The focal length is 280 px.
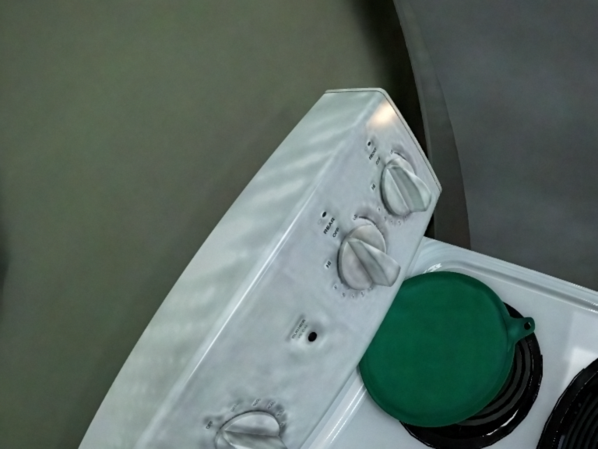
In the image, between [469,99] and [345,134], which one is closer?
[345,134]

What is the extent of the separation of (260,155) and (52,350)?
0.941ft

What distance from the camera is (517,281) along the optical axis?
0.912 ft

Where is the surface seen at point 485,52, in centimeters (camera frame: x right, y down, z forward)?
(26.4, -24.3, 27.6)

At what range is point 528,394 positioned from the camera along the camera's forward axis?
0.644 ft

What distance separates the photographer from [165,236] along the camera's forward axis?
23.0cm

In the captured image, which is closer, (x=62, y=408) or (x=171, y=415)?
(x=171, y=415)

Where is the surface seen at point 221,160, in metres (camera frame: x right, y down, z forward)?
(-0.075, -0.062, 0.257)

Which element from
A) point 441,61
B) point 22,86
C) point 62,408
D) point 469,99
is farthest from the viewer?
point 469,99

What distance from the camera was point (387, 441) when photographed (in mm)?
246

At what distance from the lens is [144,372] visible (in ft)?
0.491

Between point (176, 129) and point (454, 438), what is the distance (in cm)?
42.6

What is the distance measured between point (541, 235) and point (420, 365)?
48.2 centimetres

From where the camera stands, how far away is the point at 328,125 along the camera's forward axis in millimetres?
215

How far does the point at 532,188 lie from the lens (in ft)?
1.316

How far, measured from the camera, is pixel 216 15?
0.200 meters

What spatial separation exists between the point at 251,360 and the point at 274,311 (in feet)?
0.116
